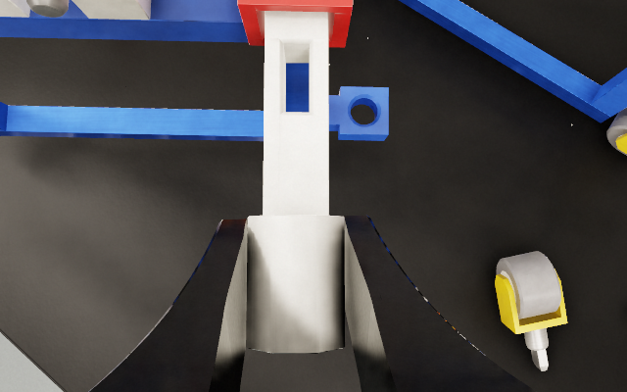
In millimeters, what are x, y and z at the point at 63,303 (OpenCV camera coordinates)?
(-174, 75, 378)

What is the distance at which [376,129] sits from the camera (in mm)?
289

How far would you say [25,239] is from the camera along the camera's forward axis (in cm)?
38.6

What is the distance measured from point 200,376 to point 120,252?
32.0 centimetres

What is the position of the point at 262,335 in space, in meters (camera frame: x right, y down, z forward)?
(-0.012, 0.033, 0.128)

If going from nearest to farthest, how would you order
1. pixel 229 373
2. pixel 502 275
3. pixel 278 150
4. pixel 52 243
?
pixel 229 373, pixel 278 150, pixel 502 275, pixel 52 243

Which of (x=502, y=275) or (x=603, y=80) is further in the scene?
(x=603, y=80)

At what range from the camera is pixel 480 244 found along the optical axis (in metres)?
0.38

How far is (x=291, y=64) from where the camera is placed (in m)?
0.19

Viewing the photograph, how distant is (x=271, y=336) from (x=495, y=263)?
0.940ft

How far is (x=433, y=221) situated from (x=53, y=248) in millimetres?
269

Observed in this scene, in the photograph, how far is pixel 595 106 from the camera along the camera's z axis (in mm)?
366

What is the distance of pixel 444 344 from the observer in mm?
94

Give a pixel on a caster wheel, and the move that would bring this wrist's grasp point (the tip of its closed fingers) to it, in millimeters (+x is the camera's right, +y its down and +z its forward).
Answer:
(526, 303), offset (136, 53, 191)

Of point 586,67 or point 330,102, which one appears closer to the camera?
point 330,102

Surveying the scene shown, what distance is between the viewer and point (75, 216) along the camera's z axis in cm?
38.9

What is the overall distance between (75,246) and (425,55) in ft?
0.95

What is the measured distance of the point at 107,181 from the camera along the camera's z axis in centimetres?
39.2
